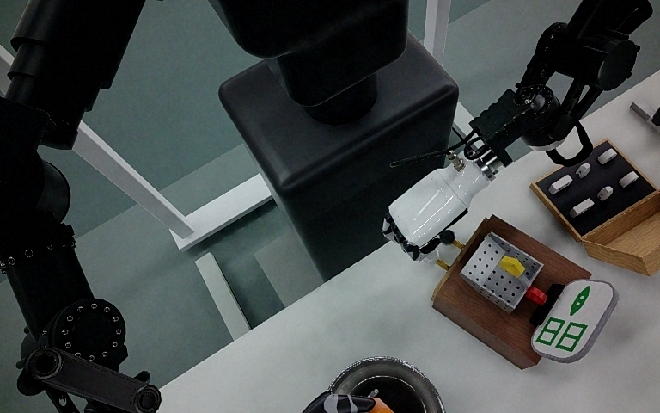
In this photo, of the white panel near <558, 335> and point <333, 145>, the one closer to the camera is the white panel near <558, 335>.
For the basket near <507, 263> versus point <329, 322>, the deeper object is point <329, 322>.
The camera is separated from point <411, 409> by 701 millimetres.
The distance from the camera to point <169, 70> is 2100 millimetres.
